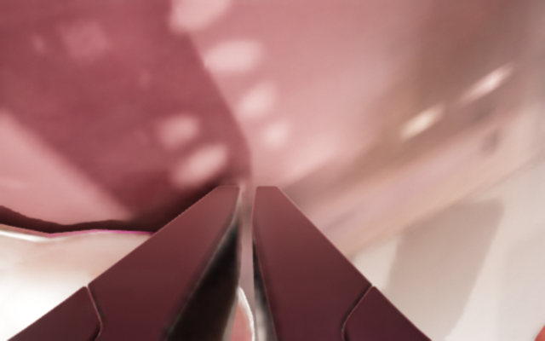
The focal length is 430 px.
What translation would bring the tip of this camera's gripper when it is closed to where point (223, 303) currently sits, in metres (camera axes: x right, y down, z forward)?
(-0.002, 0.013, -0.020)

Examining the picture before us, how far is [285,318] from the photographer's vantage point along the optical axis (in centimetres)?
3.8

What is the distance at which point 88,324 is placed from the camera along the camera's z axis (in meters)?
0.04

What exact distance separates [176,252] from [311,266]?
16mm

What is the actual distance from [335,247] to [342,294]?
1.0cm

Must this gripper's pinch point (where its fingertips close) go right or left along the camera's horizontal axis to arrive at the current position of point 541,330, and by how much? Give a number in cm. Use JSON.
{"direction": "right", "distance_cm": 15.3}

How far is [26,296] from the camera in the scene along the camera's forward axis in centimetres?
6.7

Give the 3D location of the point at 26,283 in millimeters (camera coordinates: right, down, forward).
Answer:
(-37, 17, 65)

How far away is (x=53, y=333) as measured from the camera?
0.04 meters

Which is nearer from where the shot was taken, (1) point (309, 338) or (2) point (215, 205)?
(1) point (309, 338)

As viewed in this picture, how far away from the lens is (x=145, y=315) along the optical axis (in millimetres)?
38

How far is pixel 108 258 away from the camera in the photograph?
72 mm

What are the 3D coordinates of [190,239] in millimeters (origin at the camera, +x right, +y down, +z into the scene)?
(-10, 9, 54)

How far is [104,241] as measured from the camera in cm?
6.7

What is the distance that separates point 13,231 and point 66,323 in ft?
0.09

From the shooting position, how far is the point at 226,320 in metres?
0.06

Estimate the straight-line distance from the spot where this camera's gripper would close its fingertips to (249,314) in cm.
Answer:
2.6

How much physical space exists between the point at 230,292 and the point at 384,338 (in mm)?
33

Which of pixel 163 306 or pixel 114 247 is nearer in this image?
pixel 163 306

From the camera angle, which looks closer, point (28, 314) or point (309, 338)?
point (309, 338)

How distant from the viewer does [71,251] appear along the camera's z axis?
0.215 ft

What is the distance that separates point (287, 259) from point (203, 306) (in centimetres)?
1.1

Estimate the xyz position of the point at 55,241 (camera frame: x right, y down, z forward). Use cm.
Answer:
(-3.1, 1.0, 6.2)
